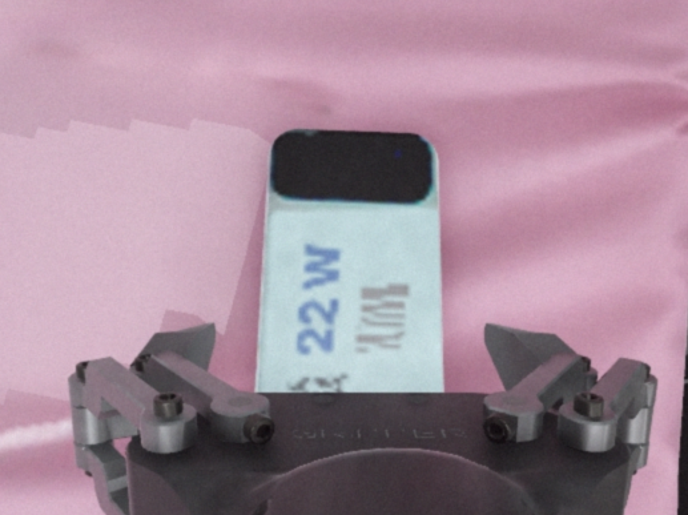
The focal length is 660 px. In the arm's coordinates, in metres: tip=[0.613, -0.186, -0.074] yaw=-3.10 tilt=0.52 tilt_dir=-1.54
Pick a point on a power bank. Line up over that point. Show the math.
Power bank: at (322, 209)
Going straight down, the gripper lands at: (348, 325)
Gap right in the image: about -0.009 m
Gap up in the image: about 0.045 m
Image right, in the arm's axes = (cos(yaw), sin(yaw)) = (cos(-3.10), sin(-3.10)) = (-0.999, -0.042)
Image up, in the arm's axes = (-sin(yaw), cos(yaw)) = (0.042, -0.999)
Move = gap right * image right + gap up * image up = -0.009 * (-0.999, -0.042) + 0.045 * (0.042, -0.999) = (0.011, -0.045) m
New position = tip + move = (0.613, -0.186) + (0.011, -0.045) = (0.624, -0.231) m
Length of the move = sqrt(0.011^2 + (-0.045)^2) = 0.046 m
Lined up to begin with (within 0.02 m)? 0.046 >= 0.02, so no
